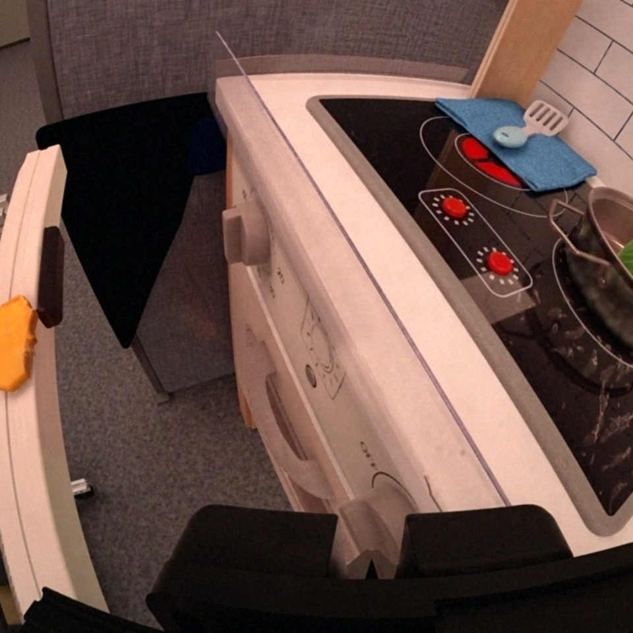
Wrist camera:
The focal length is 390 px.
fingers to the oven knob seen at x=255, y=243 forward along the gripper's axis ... 11.0 centimeters
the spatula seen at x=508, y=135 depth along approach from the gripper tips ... 14.3 centimeters
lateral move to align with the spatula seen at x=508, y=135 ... 8.9 centimeters right
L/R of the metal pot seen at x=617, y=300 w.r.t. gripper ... right
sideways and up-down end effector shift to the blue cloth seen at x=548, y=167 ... 12.5 centimeters right; 16.6 centimeters up
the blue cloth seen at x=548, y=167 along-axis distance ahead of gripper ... 15.5 centimeters
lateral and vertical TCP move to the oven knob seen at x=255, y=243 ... 6.6 centimeters left; 11.3 centimeters up
